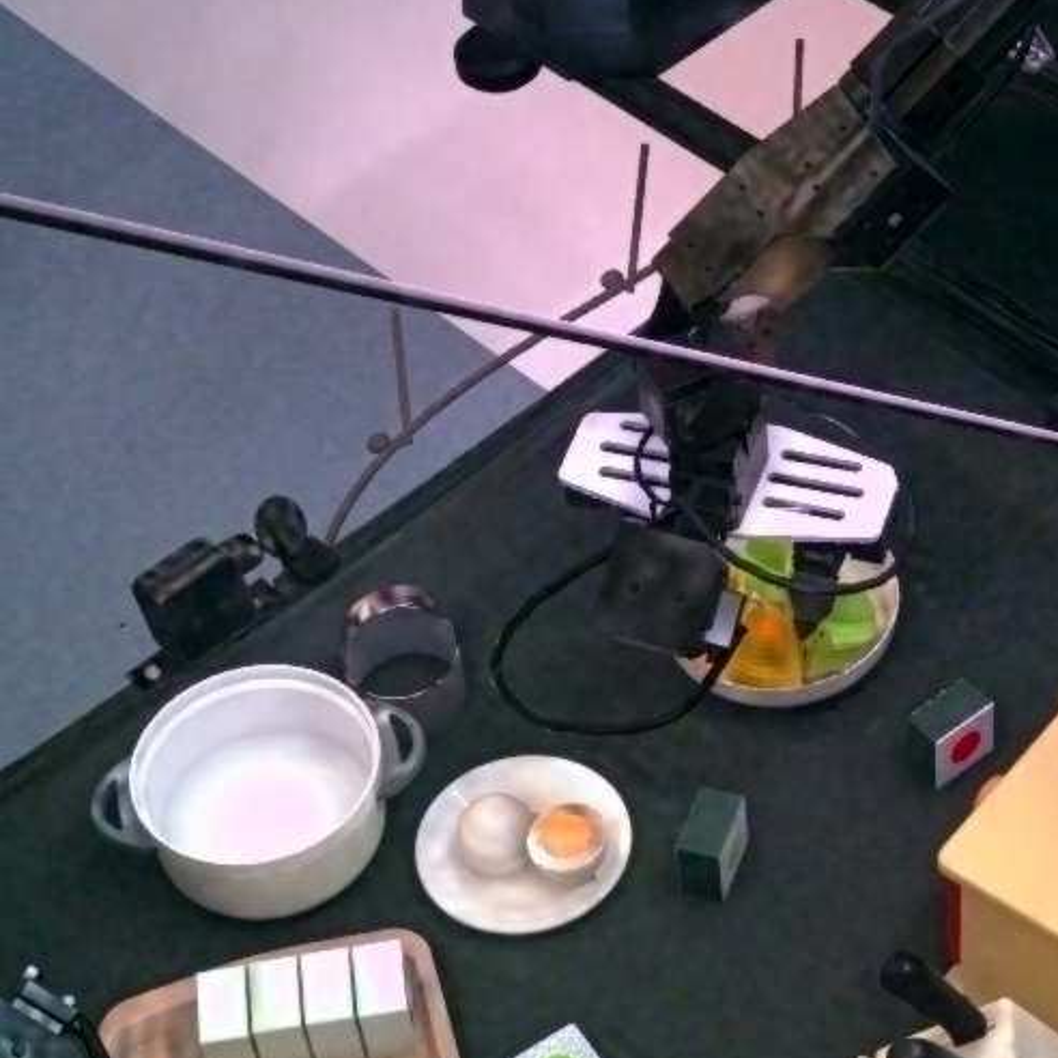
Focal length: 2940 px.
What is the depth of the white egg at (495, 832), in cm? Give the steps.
Physical span: about 3.9 cm
Edge pixels: (495, 793), (495, 878)
Apparent span = 878 - 793 = 85 px
Depth = focal length * physical span / apparent span = 2940 * 3.9 / 85 = 134.9 cm
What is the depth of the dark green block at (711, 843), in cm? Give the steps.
Physical span: about 5.0 cm
Edge pixels: (691, 894), (732, 793)
Apparent span = sqrt((732 - 691)^2 + (894 - 793)^2) = 109 px
Depth = focal length * physical span / apparent span = 2940 * 5.0 / 109 = 134.9 cm
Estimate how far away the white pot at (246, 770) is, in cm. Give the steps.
Physical span: about 12.0 cm
Edge pixels: (192, 900), (315, 671)
Apparent span = sqrt((315 - 192)^2 + (900 - 671)^2) = 260 px
Depth = focal length * physical span / apparent span = 2940 * 12.0 / 260 = 135.7 cm
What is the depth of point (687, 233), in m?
1.220
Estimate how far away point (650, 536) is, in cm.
124.2
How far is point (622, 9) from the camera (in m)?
1.722
